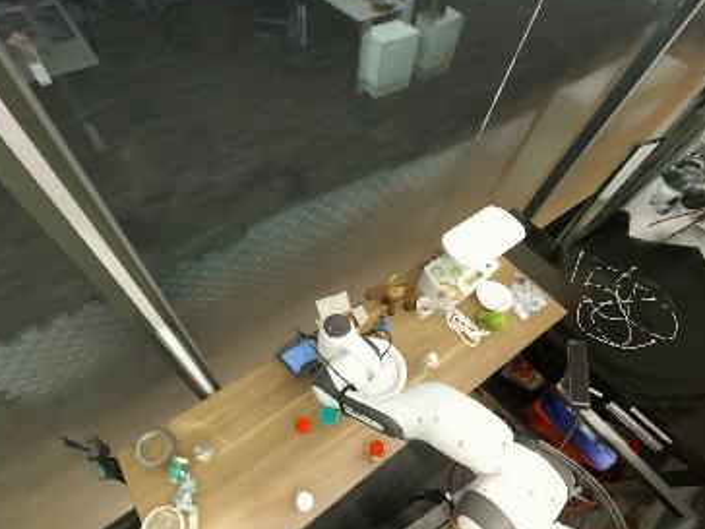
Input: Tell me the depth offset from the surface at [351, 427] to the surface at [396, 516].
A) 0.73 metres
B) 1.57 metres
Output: A) 0.73 metres
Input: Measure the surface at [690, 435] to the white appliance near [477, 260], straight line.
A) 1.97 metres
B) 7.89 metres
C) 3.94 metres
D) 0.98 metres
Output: D) 0.98 metres
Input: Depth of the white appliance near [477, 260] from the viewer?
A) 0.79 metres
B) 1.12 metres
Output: B) 1.12 metres
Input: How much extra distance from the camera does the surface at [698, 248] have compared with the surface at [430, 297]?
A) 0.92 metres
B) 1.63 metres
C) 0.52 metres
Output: C) 0.52 metres
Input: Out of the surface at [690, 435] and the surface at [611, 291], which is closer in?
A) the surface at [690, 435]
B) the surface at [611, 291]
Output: A) the surface at [690, 435]
